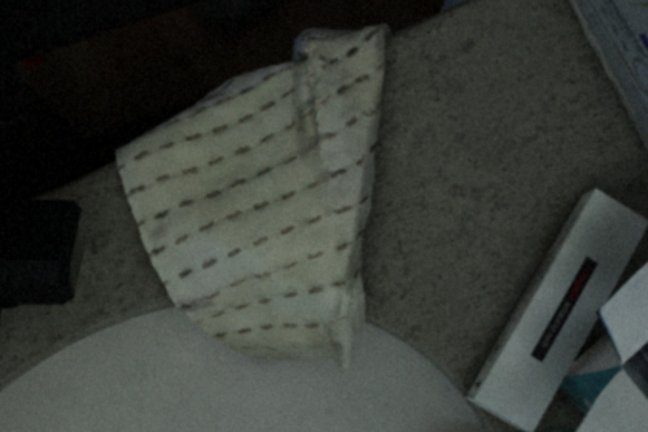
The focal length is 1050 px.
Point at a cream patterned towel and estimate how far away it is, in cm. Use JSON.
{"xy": [220, 168], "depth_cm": 69.7}
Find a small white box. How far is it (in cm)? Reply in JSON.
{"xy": [559, 338], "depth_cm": 65.0}
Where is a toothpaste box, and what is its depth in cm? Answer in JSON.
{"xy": [647, 45], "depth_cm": 63.2}
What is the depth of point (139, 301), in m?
0.693
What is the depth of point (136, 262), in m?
0.698
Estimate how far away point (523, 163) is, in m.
0.715
